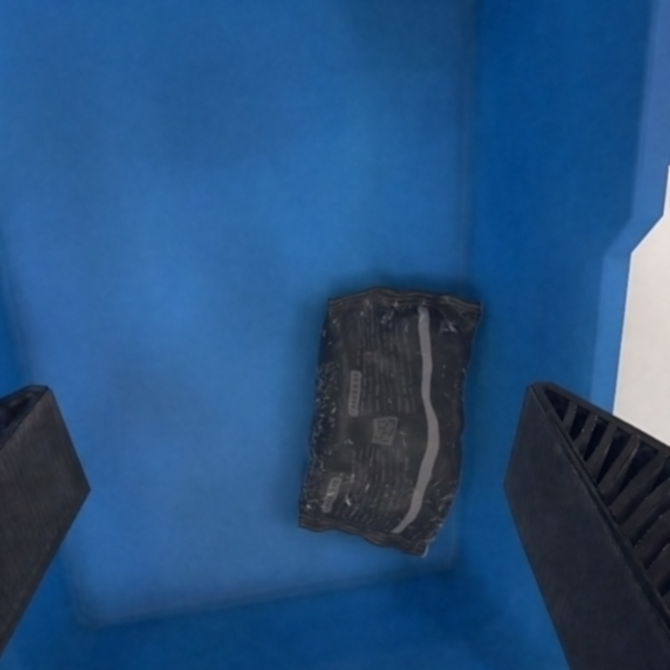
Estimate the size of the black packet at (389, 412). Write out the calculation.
Real size ~ 11.8 cm
Edges: (372, 544), (405, 289)
Size in the image = sqrt((405 - 372)**2 + (544 - 289)**2) = 257 px
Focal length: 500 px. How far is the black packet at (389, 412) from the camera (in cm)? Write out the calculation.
Depth = focal length * real size / size in the image = 500 * 11.8 / 257 = 23.0 cm
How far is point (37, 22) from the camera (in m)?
0.172
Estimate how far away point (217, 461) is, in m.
0.225
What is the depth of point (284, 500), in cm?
23.6
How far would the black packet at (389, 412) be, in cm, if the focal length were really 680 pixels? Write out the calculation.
Depth = focal length * real size / size in the image = 680 * 11.8 / 257 = 31.2 cm
